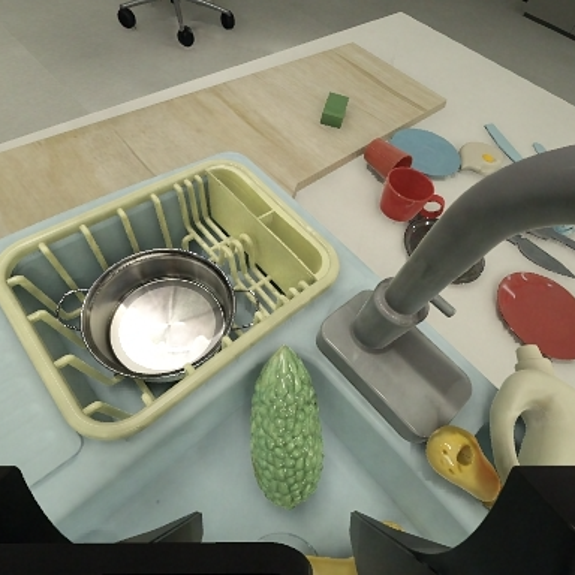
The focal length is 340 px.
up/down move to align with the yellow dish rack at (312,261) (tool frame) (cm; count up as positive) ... 8.0
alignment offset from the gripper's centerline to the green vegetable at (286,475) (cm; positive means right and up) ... (0.4, -2.0)
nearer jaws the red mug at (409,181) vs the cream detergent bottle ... cream detergent bottle
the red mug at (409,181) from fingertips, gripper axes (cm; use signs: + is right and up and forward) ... (15.9, 14.0, 33.0)
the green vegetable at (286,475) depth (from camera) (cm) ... 18.4
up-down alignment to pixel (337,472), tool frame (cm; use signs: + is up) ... -5.1
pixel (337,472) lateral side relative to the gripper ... right
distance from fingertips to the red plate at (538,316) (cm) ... 36.2
